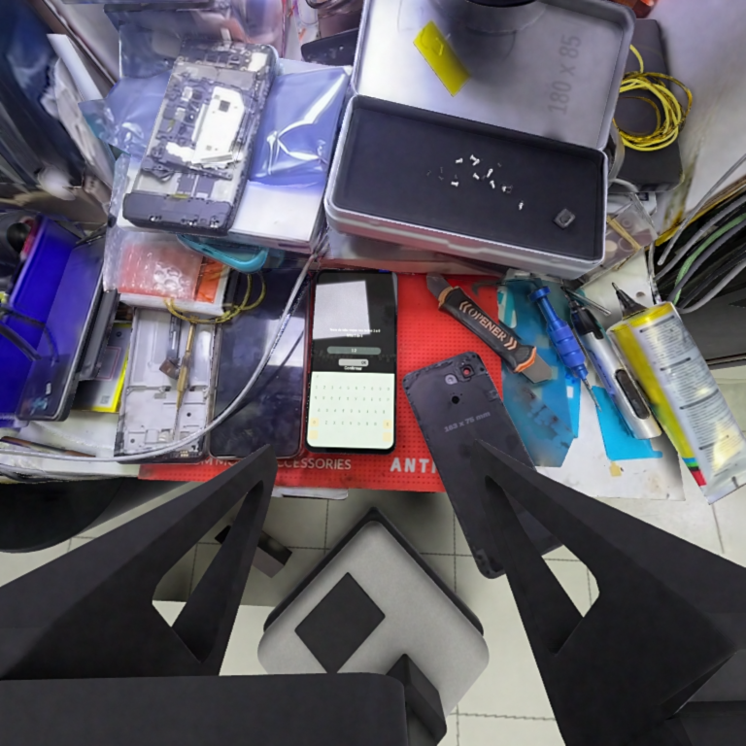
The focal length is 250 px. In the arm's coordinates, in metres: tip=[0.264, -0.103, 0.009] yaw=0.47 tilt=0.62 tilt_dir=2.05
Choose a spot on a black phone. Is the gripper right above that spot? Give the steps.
Black phone: at (364, 415)
Where the gripper would land: (374, 436)
Gap right in the picture ~ -0.008 m
Gap up in the picture ~ 0.017 m
Picture right, in the arm's axes = (cos(yaw), sin(yaw)) = (cos(0.47), sin(0.47)) = (0.892, 0.453)
Picture up, in the arm's axes = (-sin(yaw), cos(yaw)) = (-0.453, 0.892)
Move = gap right * picture right + gap up * picture up = -0.008 * (0.892, 0.453) + 0.017 * (-0.453, 0.892) = (-0.015, 0.012) m
Goal = tip + move = (0.264, -0.103) + (-0.015, 0.012) = (0.249, -0.091) m
Length of the move = sqrt((-0.015)**2 + 0.012**2) = 0.019 m
Lined up (within 0.02 m)? 0.019 < 0.02, so yes
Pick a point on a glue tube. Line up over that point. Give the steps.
Glue tube: at (692, 428)
Where the gripper would land: (374, 436)
Gap right in the picture ~ 0.234 m
Gap up in the picture ~ 0.002 m
Picture right, in the arm's axes = (cos(yaw), sin(yaw)) = (cos(0.47), sin(0.47)) = (0.892, 0.453)
Picture up, in the arm's axes = (-sin(yaw), cos(yaw)) = (-0.453, 0.892)
Move = gap right * picture right + gap up * picture up = 0.234 * (0.892, 0.453) + 0.002 * (-0.453, 0.892) = (0.208, 0.108) m
Goal = tip + move = (0.264, -0.103) + (0.208, 0.108) = (0.472, 0.005) m
Length of the move = sqrt(0.208**2 + 0.108**2) = 0.234 m
Lined up already (within 0.02 m)? 0.234 >= 0.02, so no
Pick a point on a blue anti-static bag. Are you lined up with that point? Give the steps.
Blue anti-static bag: at (308, 136)
Where the gripper would land: (374, 436)
Gap right in the picture ~ -0.041 m
Gap up in the picture ~ 0.208 m
Picture right, in the arm's axes = (cos(yaw), sin(yaw)) = (cos(0.47), sin(0.47)) = (0.892, 0.453)
Picture up, in the arm's axes = (-sin(yaw), cos(yaw)) = (-0.453, 0.892)
Move = gap right * picture right + gap up * picture up = -0.041 * (0.892, 0.453) + 0.208 * (-0.453, 0.892) = (-0.131, 0.167) m
Goal = tip + move = (0.264, -0.103) + (-0.131, 0.167) = (0.133, 0.064) m
Length of the move = sqrt((-0.131)**2 + 0.167**2) = 0.212 m
Lined up (within 0.02 m)? 0.212 >= 0.02, so no
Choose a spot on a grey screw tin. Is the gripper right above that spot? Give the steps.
Grey screw tin: at (535, 85)
Where the gripper would land: (374, 436)
Gap right in the picture ~ 0.131 m
Gap up in the picture ~ 0.264 m
Picture right, in the arm's axes = (cos(yaw), sin(yaw)) = (cos(0.47), sin(0.47)) = (0.892, 0.453)
Picture up, in the arm's axes = (-sin(yaw), cos(yaw)) = (-0.453, 0.892)
Move = gap right * picture right + gap up * picture up = 0.131 * (0.892, 0.453) + 0.264 * (-0.453, 0.892) = (-0.003, 0.295) m
Goal = tip + move = (0.264, -0.103) + (-0.003, 0.295) = (0.261, 0.192) m
Length of the move = sqrt((-0.003)**2 + 0.295**2) = 0.295 m
Lined up (within 0.02 m)? 0.295 >= 0.02, so no
